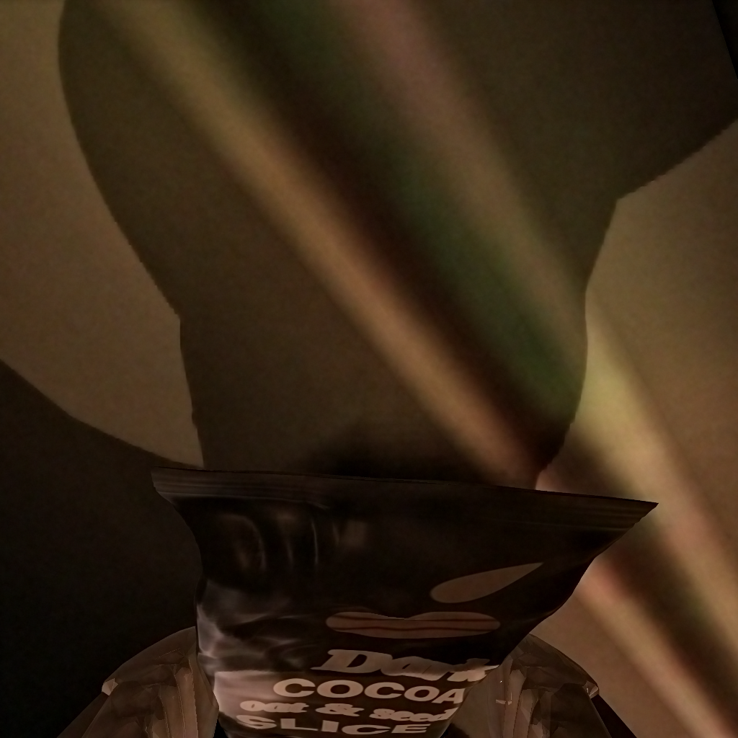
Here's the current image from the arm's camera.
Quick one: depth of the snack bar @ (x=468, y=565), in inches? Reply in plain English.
That's 2.1 in.
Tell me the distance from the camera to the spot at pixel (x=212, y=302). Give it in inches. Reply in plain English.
About 3.2 in.
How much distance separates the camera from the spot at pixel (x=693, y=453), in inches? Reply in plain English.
Depth: 3.8 in.
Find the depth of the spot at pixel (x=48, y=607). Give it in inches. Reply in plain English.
It's roughly 4.7 in from the lens.
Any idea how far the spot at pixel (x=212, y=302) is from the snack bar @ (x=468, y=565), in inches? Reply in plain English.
The distance is about 2.9 in.
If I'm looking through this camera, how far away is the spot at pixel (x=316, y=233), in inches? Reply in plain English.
Estimated at 3.0 in.
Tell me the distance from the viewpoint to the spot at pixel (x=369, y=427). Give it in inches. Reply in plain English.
Estimated at 3.6 in.
